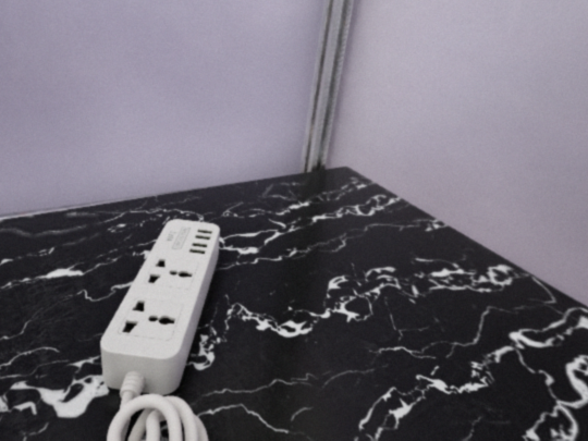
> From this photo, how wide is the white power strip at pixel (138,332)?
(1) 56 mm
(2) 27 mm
1
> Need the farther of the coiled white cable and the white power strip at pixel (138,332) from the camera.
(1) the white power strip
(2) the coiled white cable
1
